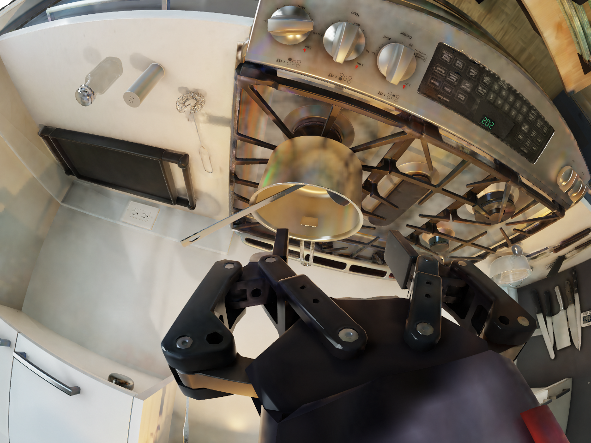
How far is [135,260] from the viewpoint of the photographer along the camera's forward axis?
0.714 meters

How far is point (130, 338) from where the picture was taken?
612mm

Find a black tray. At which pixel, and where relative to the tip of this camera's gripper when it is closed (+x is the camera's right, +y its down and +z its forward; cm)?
[99,156], offset (-53.8, -18.2, 36.4)

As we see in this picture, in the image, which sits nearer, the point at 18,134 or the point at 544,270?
the point at 18,134

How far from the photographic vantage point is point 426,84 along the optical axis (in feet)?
0.961

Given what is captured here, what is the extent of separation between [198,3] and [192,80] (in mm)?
168

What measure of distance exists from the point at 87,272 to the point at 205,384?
87.4cm

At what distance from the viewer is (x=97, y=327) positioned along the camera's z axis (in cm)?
59.1

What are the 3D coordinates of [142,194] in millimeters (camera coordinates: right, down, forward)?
(-448, -78, 676)

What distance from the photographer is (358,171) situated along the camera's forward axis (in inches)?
14.86

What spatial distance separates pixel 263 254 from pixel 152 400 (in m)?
0.471

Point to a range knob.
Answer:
[284, 30]

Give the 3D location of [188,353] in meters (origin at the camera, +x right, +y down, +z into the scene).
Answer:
(-0.031, 0.038, 0.065)

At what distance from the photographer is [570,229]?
0.491 m

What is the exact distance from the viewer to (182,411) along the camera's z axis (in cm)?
55.9

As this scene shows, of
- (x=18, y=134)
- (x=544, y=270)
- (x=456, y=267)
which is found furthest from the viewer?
(x=544, y=270)

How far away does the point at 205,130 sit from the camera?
0.462 meters

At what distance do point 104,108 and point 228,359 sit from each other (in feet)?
1.944

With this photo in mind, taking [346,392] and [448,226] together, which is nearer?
[346,392]

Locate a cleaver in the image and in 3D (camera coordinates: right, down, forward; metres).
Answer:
(564, 341), at (1.182, 0.526, 0.615)
